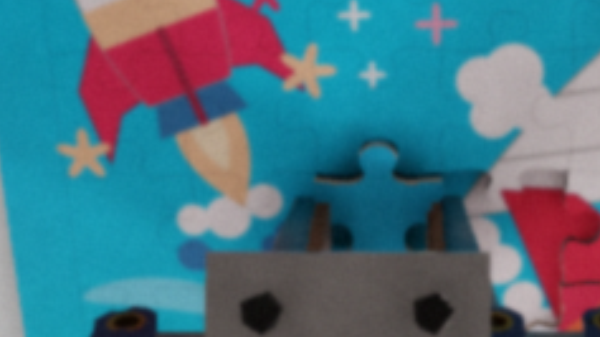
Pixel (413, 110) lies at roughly 21.6cm from the camera.
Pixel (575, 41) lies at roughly 20.7cm from the camera.
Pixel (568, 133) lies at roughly 21.4cm from the camera.
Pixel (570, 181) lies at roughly 21.8cm from the camera.
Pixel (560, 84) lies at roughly 21.0cm from the camera.
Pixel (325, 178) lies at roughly 22.6cm from the camera.
